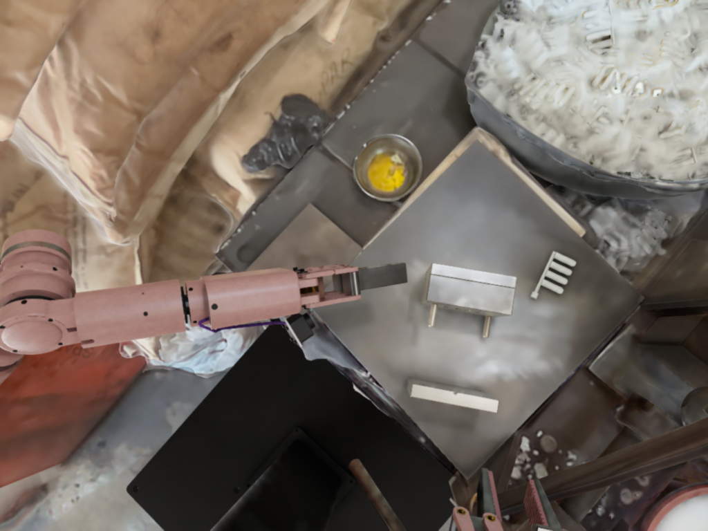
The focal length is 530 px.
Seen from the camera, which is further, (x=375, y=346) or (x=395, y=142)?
(x=395, y=142)

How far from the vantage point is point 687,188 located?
62.6cm

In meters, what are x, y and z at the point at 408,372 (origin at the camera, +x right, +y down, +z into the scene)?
(0.071, 0.137, 0.679)

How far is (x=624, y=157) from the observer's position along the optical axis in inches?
25.74

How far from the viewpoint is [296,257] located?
0.796 meters

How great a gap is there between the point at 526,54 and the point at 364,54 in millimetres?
269

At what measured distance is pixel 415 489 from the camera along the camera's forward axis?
113.3 cm

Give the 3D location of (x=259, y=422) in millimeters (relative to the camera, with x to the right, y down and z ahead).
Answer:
(-211, 349, 1177)

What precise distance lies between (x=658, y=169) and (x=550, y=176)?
0.419ft

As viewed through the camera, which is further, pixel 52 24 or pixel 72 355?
pixel 72 355

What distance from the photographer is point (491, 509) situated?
344mm

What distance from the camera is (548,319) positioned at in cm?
67.7

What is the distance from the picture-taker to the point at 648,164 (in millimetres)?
657

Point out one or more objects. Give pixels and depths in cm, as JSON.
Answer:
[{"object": "dark grey rag", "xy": [301, 123], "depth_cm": 78.4}, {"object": "tan sack", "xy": [271, 43], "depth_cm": 69.4}, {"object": "silver mould block", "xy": [452, 285], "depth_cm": 59.8}]

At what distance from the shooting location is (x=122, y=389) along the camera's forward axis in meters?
1.503

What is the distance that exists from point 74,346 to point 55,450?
51.1 centimetres

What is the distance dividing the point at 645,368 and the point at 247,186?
0.628 metres

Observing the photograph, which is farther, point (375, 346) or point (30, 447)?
point (30, 447)
